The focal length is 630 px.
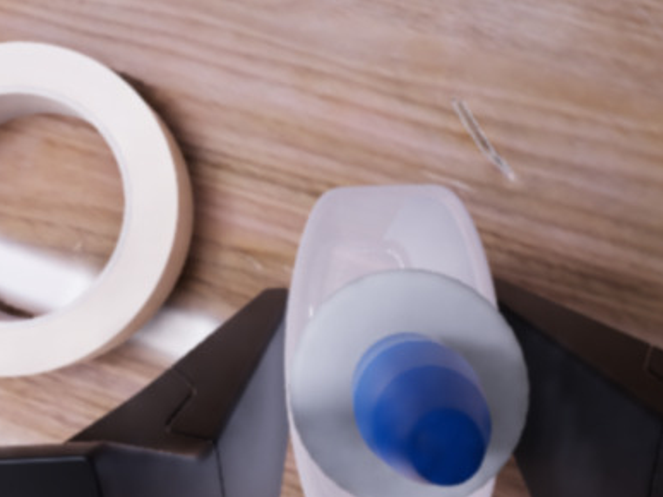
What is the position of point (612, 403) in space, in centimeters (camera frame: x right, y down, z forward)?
(2.9, 1.6, 6.7)

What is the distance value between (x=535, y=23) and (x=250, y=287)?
0.148 meters

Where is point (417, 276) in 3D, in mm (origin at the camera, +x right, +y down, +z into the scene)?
(9, 3, 70)

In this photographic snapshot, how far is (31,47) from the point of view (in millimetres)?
217

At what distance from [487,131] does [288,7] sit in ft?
0.296

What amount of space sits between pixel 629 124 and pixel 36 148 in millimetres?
226

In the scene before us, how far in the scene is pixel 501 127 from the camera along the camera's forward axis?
0.240 m

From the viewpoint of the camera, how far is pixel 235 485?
6.5cm

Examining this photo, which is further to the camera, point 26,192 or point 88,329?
point 26,192

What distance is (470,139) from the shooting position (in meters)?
0.239

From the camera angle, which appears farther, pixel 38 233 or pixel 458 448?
pixel 38 233

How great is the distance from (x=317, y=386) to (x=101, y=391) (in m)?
0.187

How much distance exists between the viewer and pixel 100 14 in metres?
0.243

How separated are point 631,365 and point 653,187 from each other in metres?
0.192

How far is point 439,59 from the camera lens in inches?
9.51

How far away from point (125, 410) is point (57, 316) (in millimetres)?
162

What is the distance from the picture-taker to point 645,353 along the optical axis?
73 mm

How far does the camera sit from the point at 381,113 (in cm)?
24.0

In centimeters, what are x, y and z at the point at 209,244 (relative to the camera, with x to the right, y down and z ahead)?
(-4.6, -0.2, 23.6)

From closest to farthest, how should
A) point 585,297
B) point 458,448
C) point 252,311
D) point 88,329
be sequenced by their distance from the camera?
point 458,448, point 252,311, point 88,329, point 585,297

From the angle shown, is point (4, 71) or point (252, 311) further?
point (4, 71)

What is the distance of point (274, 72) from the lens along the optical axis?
0.241 meters

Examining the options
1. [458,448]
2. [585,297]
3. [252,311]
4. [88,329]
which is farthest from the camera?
[585,297]
